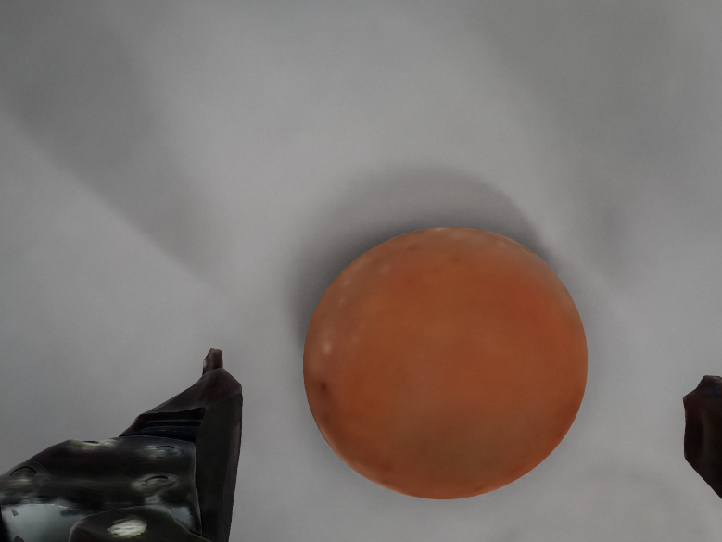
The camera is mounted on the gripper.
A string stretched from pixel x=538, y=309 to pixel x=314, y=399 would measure 4.9 cm.
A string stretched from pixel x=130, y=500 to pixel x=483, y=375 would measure 9.0 cm.
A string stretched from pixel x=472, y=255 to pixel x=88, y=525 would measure 10.9 cm.
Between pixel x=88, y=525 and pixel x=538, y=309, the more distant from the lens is pixel x=538, y=309.
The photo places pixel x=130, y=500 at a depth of 11.4 cm.
